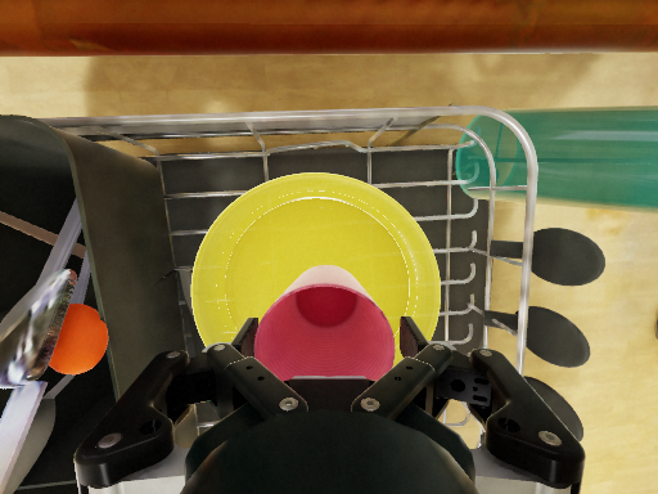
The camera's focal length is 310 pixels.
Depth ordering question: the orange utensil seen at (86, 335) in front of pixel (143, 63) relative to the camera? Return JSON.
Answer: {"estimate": true}
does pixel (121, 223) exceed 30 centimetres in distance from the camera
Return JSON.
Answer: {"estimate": false}
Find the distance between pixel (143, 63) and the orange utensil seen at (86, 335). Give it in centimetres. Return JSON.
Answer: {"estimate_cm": 24.9}
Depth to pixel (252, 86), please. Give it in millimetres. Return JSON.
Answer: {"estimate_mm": 289}
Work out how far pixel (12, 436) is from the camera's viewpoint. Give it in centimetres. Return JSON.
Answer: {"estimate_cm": 12.5}
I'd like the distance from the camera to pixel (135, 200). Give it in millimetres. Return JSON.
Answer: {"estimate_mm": 203}
